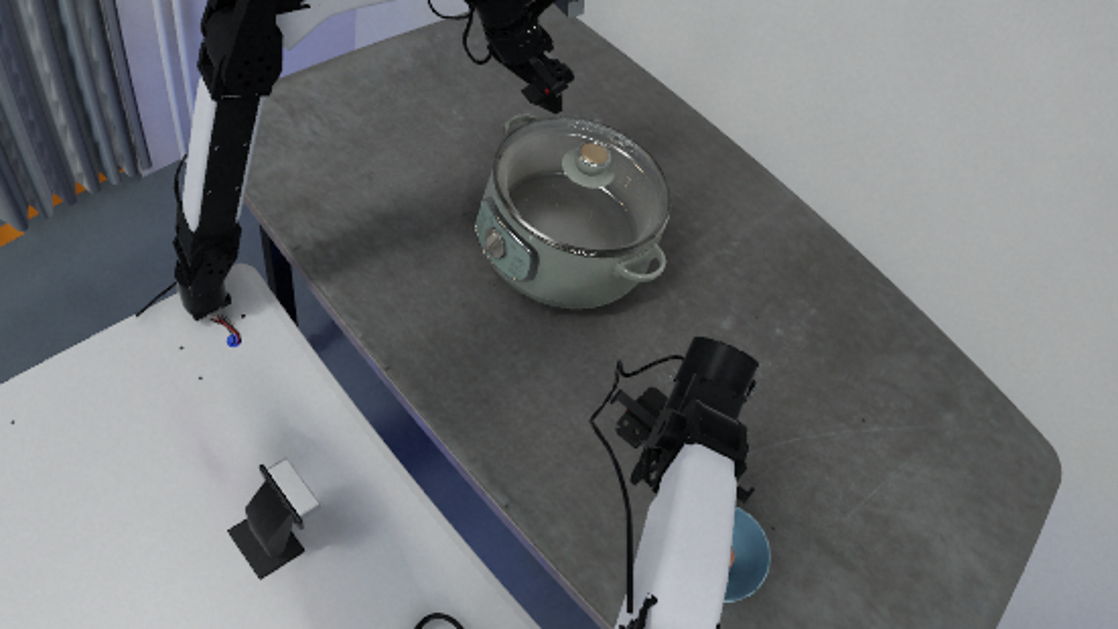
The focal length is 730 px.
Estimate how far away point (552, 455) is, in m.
0.847
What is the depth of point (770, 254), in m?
1.116
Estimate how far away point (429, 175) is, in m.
1.087
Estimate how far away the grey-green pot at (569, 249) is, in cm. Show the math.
Actual size: about 24.7 cm
Opposite edges: (475, 226), (661, 273)
Size in pixels = sqrt((661 - 475)^2 + (273 - 226)^2) = 192 px
Distance from the camera = focal length * actual size / size in pixels = 730 * 24.7 / 192 = 93.9 cm
